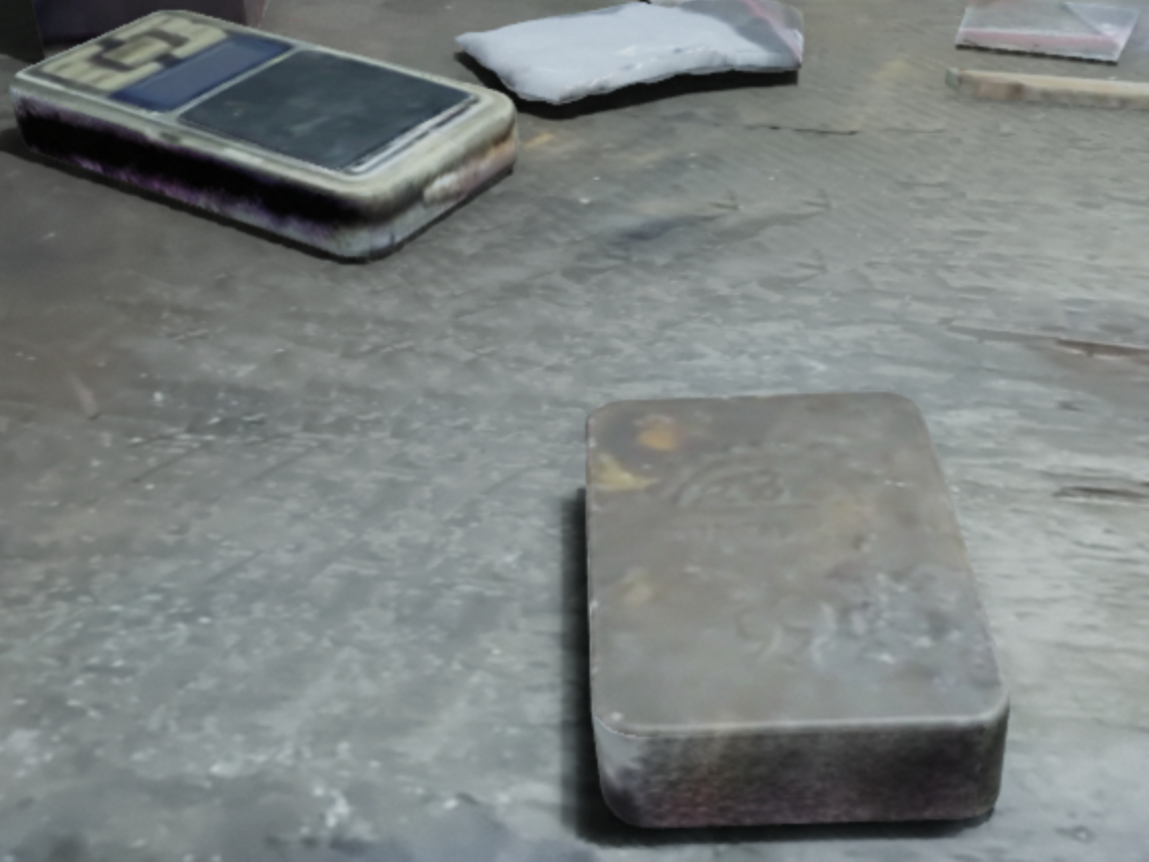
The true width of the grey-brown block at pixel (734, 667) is 6.2 cm.
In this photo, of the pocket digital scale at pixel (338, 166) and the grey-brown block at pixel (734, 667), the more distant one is the pocket digital scale.
